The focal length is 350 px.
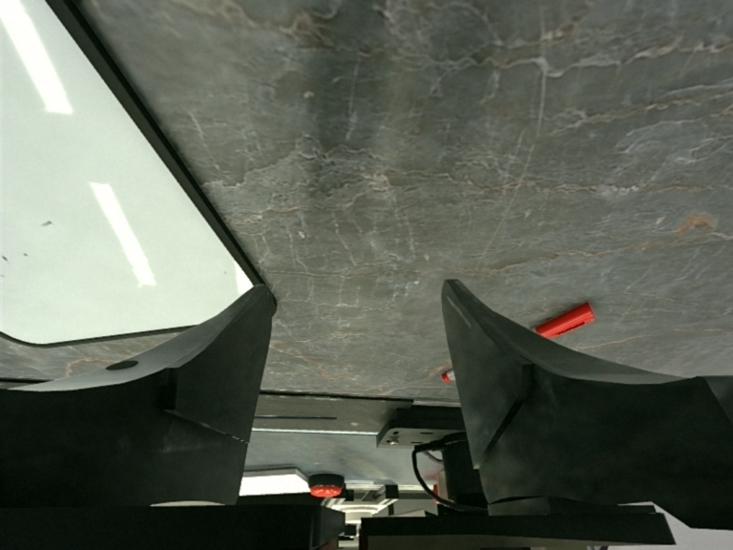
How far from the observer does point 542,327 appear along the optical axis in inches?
10.32

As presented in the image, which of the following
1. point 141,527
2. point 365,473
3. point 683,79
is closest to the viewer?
point 141,527

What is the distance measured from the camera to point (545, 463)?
0.233 ft

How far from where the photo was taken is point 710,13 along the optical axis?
11.7 cm

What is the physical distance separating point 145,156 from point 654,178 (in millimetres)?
231

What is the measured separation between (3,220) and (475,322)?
8.98 inches

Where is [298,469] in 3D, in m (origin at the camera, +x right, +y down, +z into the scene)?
(-0.126, 0.358, 0.648)

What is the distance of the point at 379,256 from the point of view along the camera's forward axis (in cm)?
20.6

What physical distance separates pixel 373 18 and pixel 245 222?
0.363 feet

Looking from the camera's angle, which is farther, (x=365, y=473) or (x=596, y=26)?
(x=365, y=473)

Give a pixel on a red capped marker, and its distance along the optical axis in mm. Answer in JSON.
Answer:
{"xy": [563, 327], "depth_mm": 252}

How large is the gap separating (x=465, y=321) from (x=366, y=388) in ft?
0.873

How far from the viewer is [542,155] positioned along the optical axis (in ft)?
0.513

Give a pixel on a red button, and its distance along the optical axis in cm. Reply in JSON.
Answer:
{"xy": [325, 480], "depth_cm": 66.9}

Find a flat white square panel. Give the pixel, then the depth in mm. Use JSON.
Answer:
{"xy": [266, 483], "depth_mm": 694}

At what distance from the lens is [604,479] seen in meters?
0.052

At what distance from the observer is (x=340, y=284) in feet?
0.741

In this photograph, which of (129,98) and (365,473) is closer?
(129,98)

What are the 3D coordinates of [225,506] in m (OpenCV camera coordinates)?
(-0.012, 0.019, 0.029)

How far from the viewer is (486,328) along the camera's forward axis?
0.318ft
